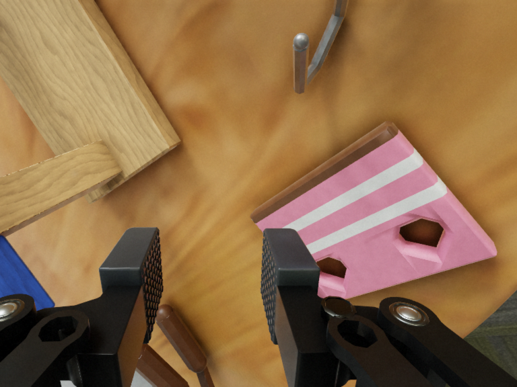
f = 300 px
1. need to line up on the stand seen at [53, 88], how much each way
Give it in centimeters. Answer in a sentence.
Adjust 9.5 centimeters to the left and 4.0 centimeters up.
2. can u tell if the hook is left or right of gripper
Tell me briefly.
Right.
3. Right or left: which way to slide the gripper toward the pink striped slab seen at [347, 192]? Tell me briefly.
Confirmed: right.
